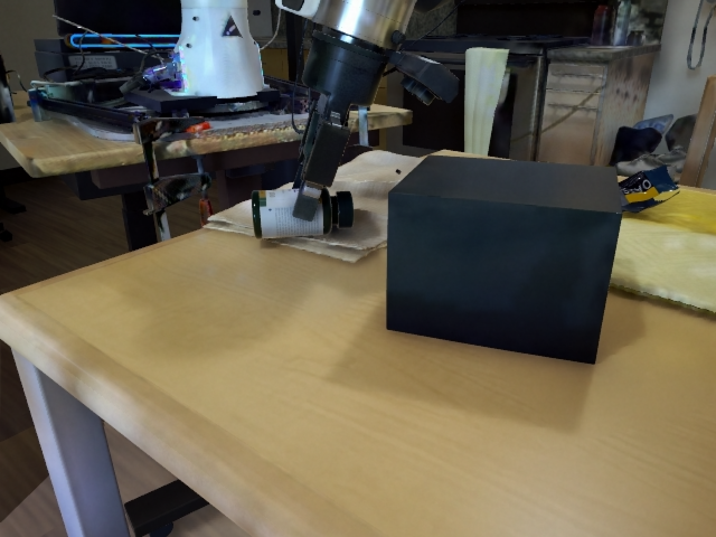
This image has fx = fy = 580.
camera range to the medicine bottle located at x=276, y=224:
23 inches
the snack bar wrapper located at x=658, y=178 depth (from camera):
25 inches
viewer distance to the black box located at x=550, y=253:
15 inches
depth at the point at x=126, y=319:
18 inches
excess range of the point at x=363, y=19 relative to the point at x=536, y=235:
5 inches
